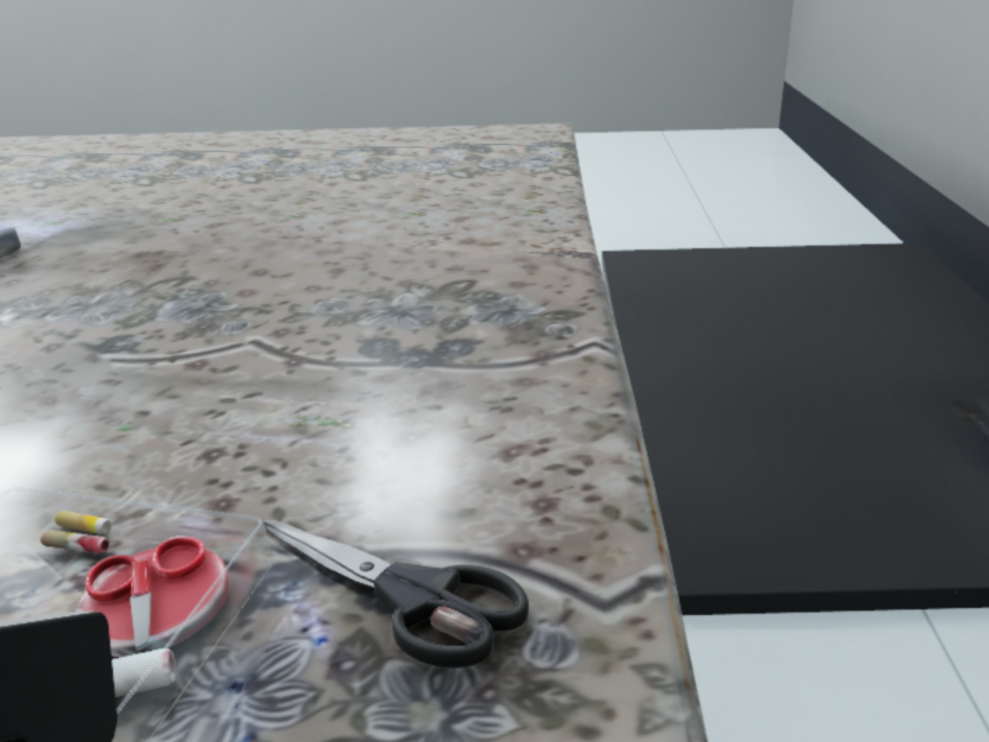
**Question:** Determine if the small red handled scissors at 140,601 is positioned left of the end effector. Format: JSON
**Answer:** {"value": true}

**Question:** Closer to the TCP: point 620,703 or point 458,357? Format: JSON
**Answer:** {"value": "point 620,703"}

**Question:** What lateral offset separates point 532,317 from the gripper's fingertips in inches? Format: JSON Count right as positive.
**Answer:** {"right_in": -0.4}

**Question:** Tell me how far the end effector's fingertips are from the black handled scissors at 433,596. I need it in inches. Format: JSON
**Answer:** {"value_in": 7.5}

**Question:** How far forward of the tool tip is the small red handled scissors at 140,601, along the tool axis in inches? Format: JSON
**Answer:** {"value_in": 6.6}

